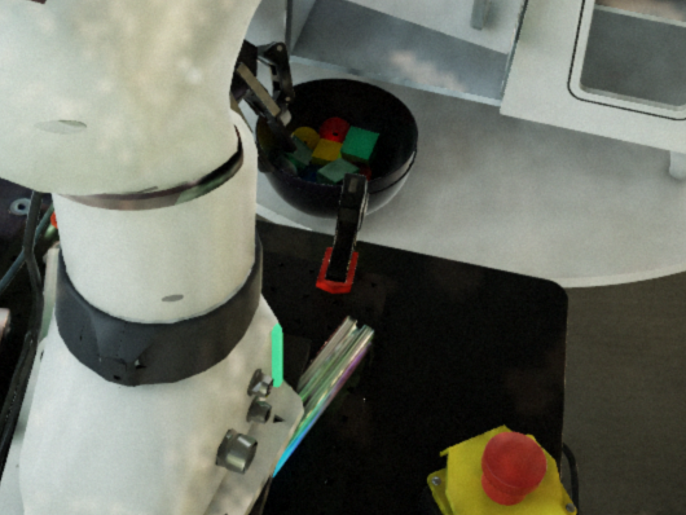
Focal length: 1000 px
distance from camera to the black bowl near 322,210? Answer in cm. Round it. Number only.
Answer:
100
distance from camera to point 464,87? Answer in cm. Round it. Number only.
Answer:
109
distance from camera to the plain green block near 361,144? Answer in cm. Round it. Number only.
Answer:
106
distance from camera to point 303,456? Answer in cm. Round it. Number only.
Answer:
69
